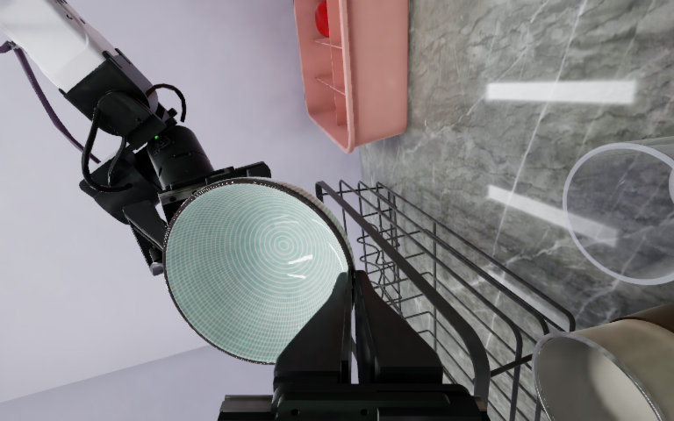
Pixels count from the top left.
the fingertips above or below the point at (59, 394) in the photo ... above
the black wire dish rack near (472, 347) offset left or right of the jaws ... right 7.3 cm
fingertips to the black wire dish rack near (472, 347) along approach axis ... 1.4 cm
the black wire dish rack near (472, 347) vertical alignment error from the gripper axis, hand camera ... down 4.2 cm
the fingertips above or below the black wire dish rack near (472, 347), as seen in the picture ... above
